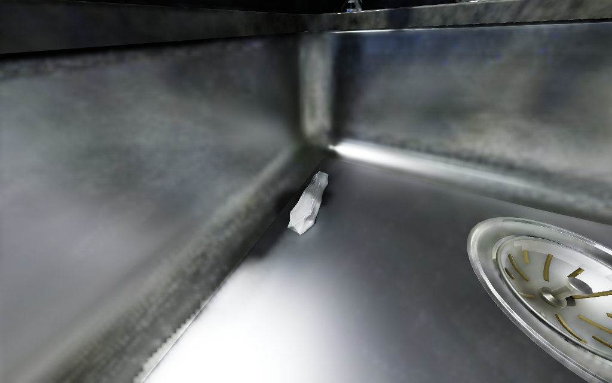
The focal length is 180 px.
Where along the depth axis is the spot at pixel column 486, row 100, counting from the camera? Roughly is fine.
~7 inches.
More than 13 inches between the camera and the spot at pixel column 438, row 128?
No.
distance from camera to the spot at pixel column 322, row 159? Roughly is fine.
~10 inches.
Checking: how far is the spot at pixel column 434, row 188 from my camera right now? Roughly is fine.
~8 inches.
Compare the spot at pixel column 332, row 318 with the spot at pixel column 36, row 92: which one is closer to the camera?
The spot at pixel column 36, row 92.
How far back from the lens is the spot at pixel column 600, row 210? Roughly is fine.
~7 inches.
